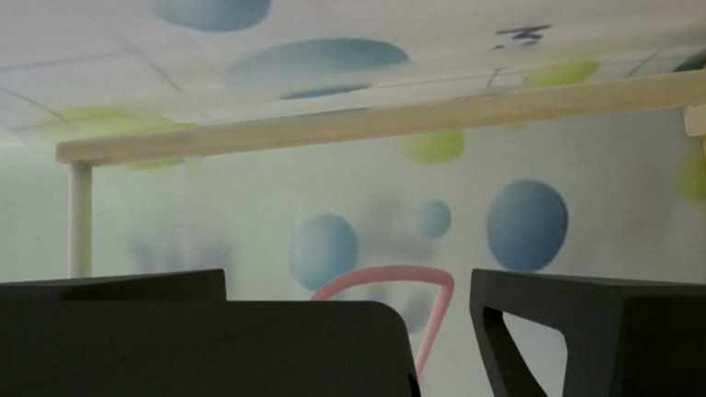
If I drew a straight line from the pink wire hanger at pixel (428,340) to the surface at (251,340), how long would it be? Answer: It's about 9.2 centimetres.
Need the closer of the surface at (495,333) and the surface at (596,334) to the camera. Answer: Going with the surface at (596,334).
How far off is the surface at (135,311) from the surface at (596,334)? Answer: 7.2 centimetres or so.
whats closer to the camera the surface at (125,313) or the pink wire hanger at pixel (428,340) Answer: The surface at (125,313) is nearer the lens.
